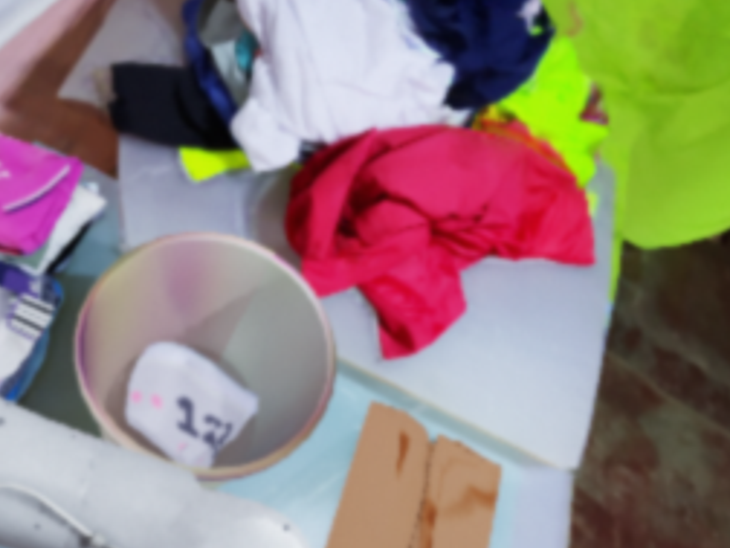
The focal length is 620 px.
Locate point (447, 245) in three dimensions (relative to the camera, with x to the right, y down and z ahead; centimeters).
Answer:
(13.7, -5.3, 112.9)

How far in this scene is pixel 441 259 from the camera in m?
1.11

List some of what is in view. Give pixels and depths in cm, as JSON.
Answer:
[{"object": "dark navy garment", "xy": [499, 39], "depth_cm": 116.4}, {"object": "crumpled white shirt", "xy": [302, 15], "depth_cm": 98.2}, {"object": "crumpled red shirt", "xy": [409, 204], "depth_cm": 96.7}]

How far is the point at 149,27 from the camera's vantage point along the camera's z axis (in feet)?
3.96

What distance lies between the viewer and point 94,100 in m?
1.07

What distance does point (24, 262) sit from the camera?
0.81 meters

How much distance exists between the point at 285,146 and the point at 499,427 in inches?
22.87

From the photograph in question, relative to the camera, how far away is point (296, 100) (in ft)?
3.28

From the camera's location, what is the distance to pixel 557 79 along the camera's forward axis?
1268 millimetres

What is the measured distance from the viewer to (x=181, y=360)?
0.91 metres

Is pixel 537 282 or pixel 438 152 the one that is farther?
pixel 537 282

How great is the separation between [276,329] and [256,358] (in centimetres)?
9.9

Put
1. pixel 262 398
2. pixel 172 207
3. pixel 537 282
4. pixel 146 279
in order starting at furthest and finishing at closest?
pixel 537 282
pixel 172 207
pixel 262 398
pixel 146 279

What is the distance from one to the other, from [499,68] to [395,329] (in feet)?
1.69

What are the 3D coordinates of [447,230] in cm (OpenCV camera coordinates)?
(13.3, -7.6, 109.1)

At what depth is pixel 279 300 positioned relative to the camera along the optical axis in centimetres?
81.4

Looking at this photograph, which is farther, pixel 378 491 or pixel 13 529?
pixel 378 491

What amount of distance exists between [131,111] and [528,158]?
715 millimetres
